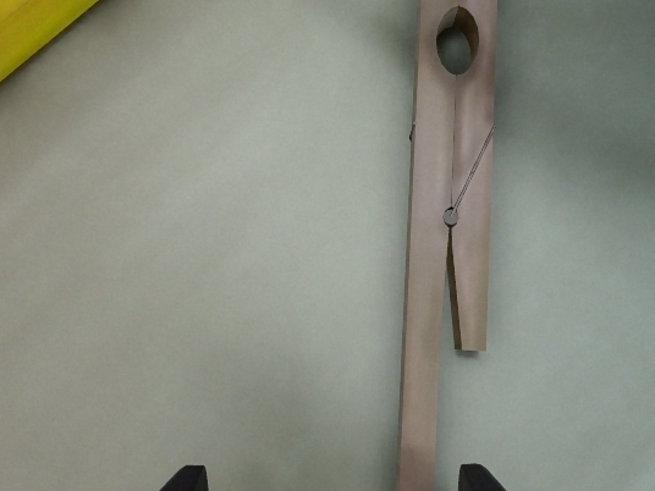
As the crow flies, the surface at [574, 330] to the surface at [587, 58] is 0.066 meters.
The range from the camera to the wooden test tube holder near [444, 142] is 0.175 meters.
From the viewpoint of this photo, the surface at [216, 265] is 0.185 meters away.
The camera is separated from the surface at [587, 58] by 0.188 meters.
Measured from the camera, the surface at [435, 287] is 0.171 meters away.
